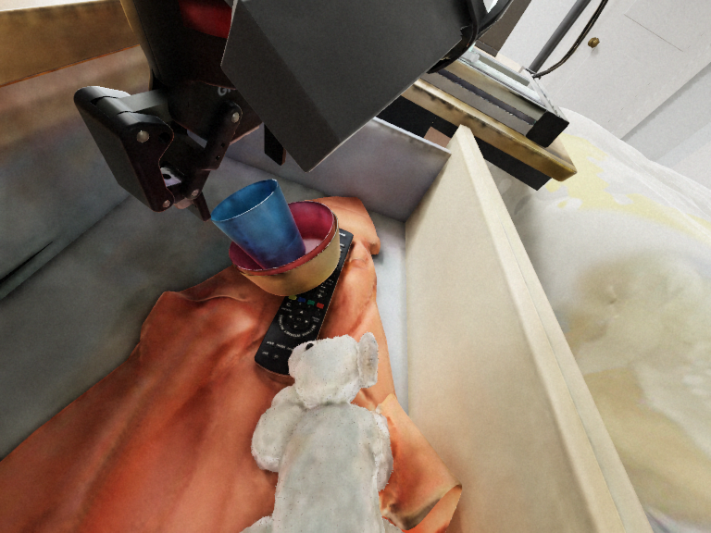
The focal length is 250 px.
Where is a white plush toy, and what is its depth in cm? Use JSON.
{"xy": [308, 437], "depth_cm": 15.6}
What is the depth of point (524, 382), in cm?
16.2
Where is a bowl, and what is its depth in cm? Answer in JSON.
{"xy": [312, 269], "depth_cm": 24.5}
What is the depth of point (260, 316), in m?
0.268
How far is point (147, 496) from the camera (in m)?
0.163
